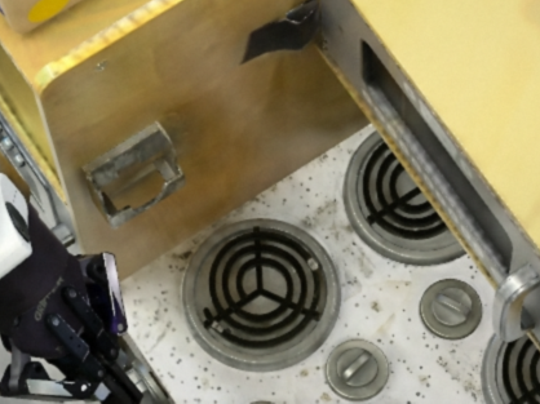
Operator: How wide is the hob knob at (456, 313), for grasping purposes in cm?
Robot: Approximately 3 centimetres
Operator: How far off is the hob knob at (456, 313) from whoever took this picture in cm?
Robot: Approximately 230 centimetres
